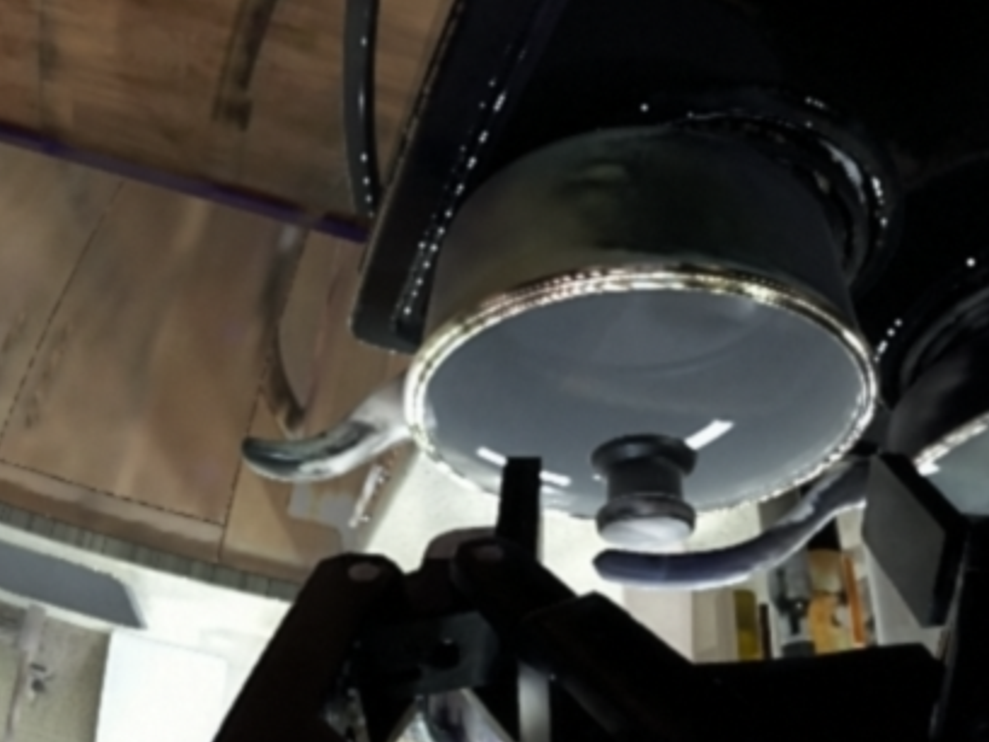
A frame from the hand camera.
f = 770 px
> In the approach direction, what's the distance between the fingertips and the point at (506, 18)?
0.131 metres forward.
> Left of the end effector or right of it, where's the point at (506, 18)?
Hmm, left.
